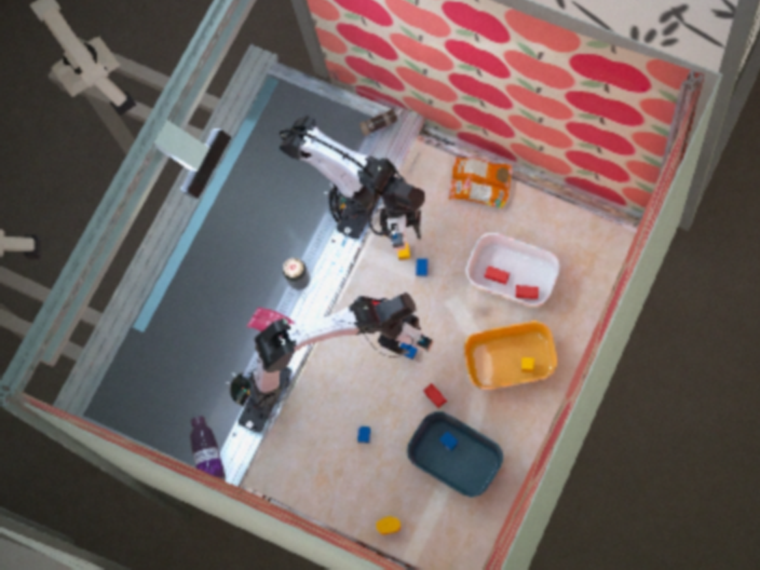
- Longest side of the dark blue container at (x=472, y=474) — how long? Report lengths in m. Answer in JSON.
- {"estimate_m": 0.24}
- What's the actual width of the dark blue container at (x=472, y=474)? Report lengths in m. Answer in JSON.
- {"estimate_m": 0.16}
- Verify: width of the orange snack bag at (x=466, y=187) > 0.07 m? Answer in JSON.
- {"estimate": true}
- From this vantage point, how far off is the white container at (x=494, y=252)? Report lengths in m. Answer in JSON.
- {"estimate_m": 4.17}
